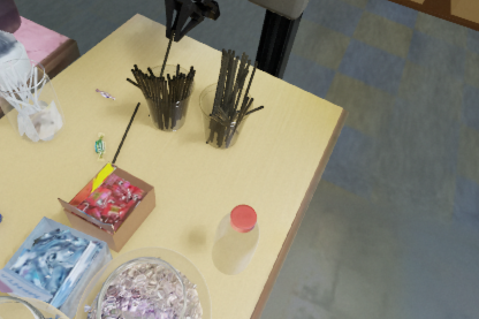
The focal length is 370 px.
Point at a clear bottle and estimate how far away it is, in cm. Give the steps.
Pixel: (237, 247)
Edge pixels: (214, 239), (254, 252)
Apparent size = √((254 - 214)² + (252 - 239)²) = 42 px
Physical size ≈ 6.5 cm
Depth = focal length · physical size / apparent size = 370 · 6.5 / 42 = 57.3 cm
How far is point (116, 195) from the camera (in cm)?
65.6
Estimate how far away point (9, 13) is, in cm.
88.4
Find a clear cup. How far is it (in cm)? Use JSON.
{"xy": [217, 137], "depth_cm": 76.3}
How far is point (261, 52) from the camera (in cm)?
130.9
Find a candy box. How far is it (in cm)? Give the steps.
Pixel: (93, 230)
Edge pixels: (86, 185), (139, 227)
Apparent size = √((139 - 86)² + (227 - 185)²) = 68 px
Physical size ≈ 12.1 cm
Depth = focal length · physical size / apparent size = 370 · 12.1 / 68 = 65.8 cm
